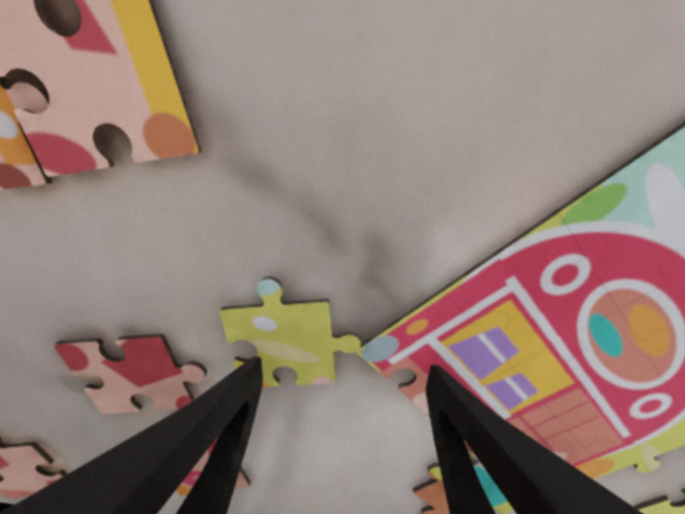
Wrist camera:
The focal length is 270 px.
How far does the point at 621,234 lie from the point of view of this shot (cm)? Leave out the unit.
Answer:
9.4
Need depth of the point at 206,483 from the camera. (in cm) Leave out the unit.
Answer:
7.8
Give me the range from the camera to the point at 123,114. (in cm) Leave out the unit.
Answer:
8.5
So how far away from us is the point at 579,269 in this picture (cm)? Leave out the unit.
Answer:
10.0
